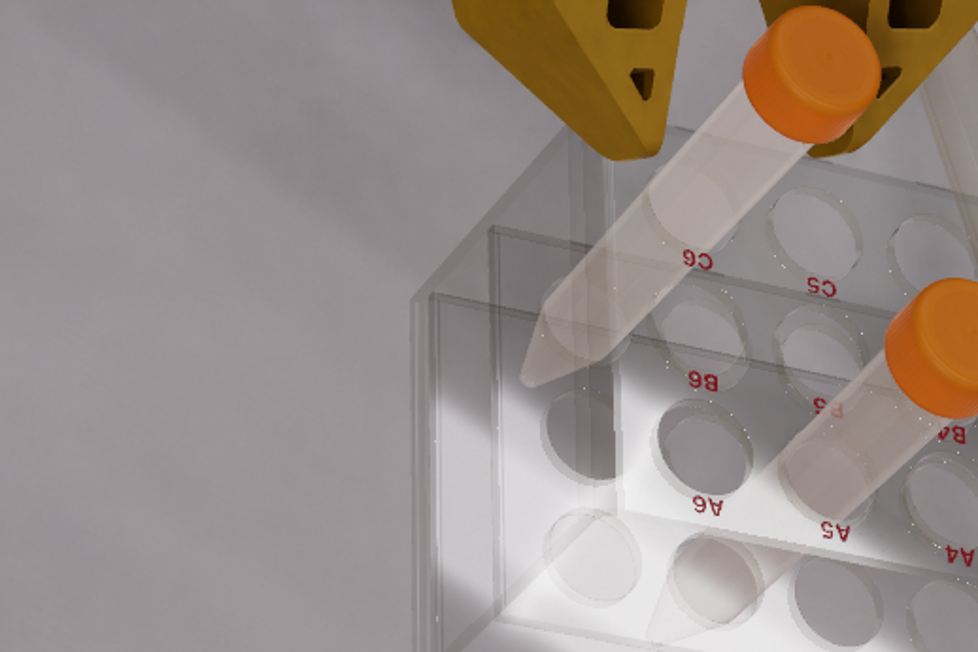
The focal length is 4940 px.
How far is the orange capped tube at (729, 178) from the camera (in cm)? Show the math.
Actual size ≈ 1.6 cm
Edges: (687, 140), (756, 203)
Apparent size = √((756 − 687)² + (203 − 140)²) = 93 px
Depth = focal length × actual size ÷ apparent size = 4940 × 1.6 ÷ 93 = 85.0 cm
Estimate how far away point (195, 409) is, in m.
0.872
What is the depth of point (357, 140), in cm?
91.7
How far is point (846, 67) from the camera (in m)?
0.812
